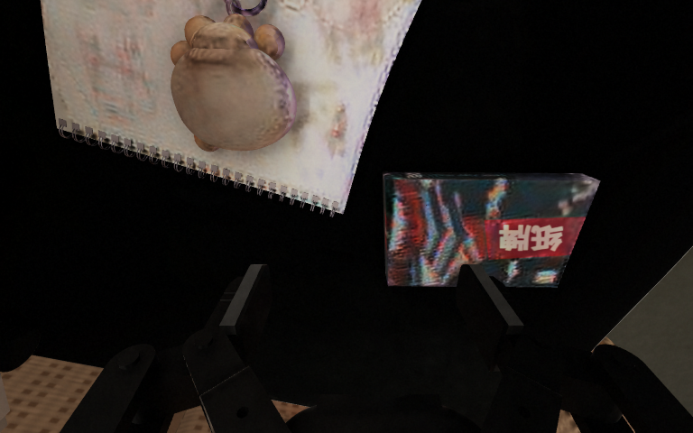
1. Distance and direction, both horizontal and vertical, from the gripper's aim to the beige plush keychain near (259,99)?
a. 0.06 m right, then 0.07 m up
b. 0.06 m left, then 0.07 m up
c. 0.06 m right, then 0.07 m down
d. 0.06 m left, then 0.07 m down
b. 0.06 m left, then 0.07 m up
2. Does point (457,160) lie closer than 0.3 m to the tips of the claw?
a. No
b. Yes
b. Yes
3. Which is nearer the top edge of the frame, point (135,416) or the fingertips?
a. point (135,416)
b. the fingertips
b. the fingertips
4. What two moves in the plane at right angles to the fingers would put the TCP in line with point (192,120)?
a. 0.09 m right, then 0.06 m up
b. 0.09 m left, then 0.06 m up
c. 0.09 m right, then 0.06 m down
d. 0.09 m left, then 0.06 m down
b. 0.09 m left, then 0.06 m up
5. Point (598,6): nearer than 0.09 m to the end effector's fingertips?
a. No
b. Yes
a. No
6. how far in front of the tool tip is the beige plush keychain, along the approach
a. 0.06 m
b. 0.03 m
a. 0.06 m
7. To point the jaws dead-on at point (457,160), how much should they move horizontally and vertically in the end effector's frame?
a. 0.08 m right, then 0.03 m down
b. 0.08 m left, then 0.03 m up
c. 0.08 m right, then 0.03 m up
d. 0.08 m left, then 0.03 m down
c. 0.08 m right, then 0.03 m up
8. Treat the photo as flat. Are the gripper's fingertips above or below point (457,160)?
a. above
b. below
b. below
